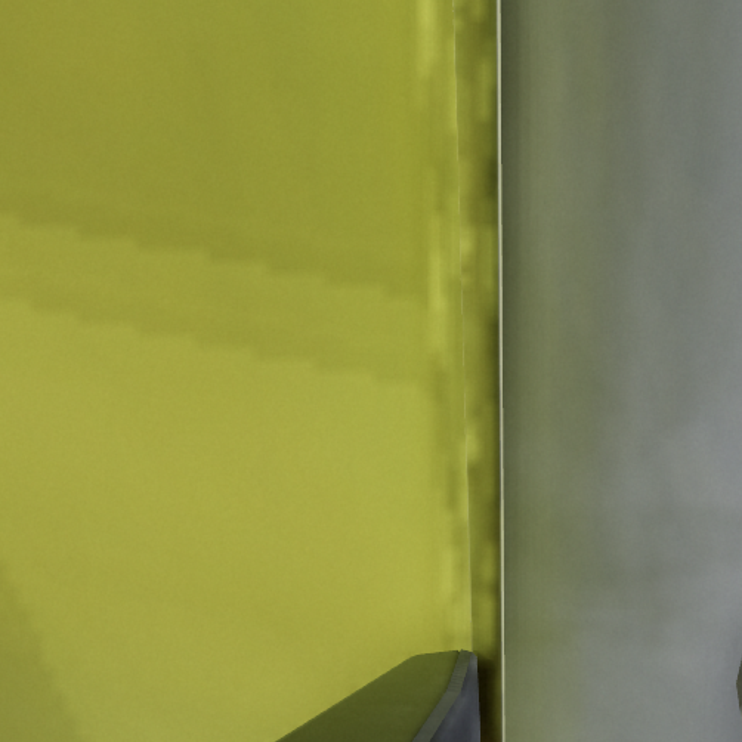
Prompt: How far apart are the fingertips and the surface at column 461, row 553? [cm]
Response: 1.8 cm

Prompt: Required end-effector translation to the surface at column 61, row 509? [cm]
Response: Left 4.9 cm, up 0.6 cm and forward 2.4 cm

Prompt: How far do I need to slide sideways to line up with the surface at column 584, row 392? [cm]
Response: Left 0.2 cm

